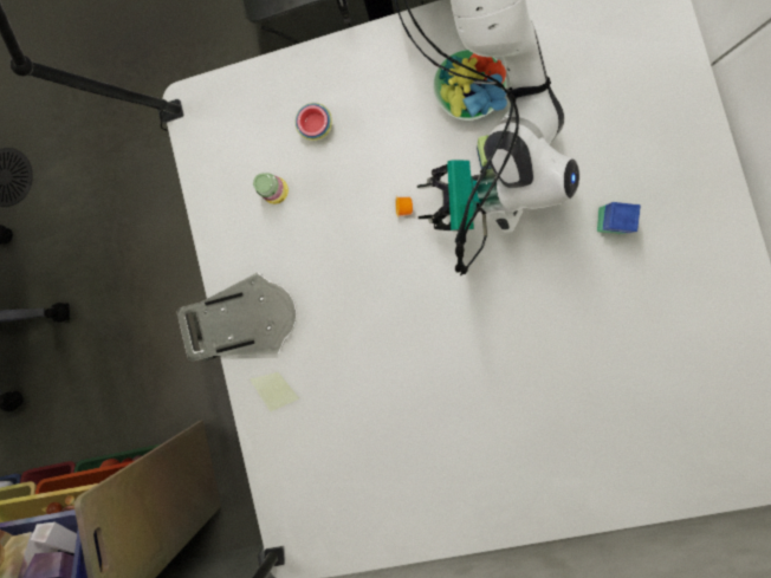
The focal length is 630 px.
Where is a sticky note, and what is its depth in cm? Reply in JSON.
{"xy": [267, 384], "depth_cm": 147.6}
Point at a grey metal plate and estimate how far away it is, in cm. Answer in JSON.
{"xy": [229, 326], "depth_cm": 148.2}
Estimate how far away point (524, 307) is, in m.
1.388
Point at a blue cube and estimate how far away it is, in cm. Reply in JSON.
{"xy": [611, 221], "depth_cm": 126.2}
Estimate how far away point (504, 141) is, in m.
1.084
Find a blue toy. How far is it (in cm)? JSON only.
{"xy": [475, 102], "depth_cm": 131.9}
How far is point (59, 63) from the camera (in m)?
2.296
